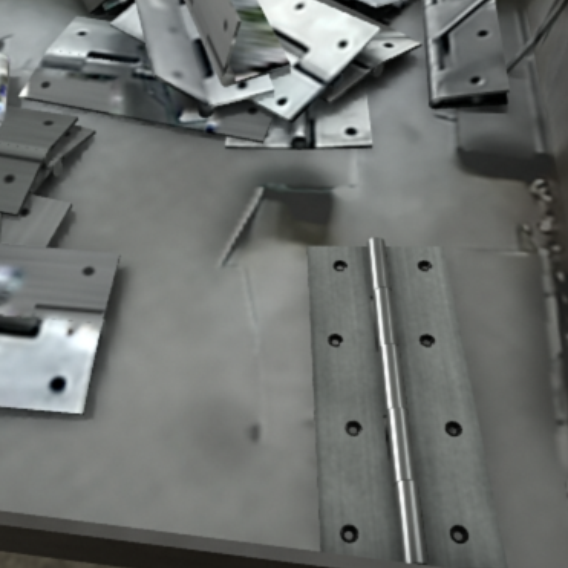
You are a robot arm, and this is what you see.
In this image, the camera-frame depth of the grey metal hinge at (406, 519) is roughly 21.5 centimetres.
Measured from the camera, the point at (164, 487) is 22.7 centimetres away.
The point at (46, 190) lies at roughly 31.0 centimetres from the camera.
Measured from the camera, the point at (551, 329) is 27.0 centimetres away.
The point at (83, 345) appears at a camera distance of 24.9 centimetres.
